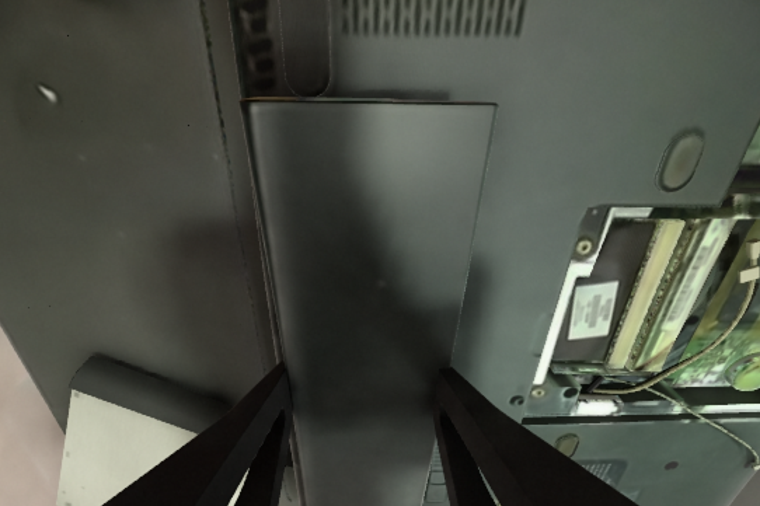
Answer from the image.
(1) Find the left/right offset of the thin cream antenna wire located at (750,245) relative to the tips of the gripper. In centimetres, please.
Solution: right by 13.1 centimetres
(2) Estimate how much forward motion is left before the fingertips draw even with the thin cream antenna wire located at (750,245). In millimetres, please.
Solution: 16 millimetres
